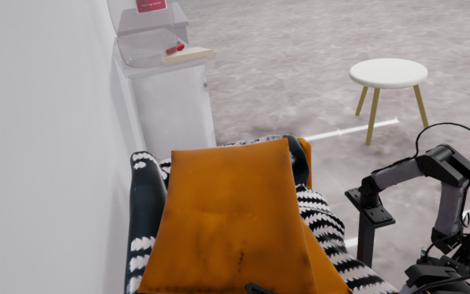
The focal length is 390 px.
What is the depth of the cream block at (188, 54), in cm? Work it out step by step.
True size ≈ 22.8 cm
Opposite edges: (163, 59), (212, 50)
Size in pixels = sqrt((212 - 163)^2 + (59 - 50)^2) = 50 px
Distance from the camera = focal length * true size / size in pixels = 390 * 22.8 / 50 = 177.8 cm
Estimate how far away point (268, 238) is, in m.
0.895
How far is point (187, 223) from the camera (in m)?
0.937
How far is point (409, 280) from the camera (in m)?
0.691
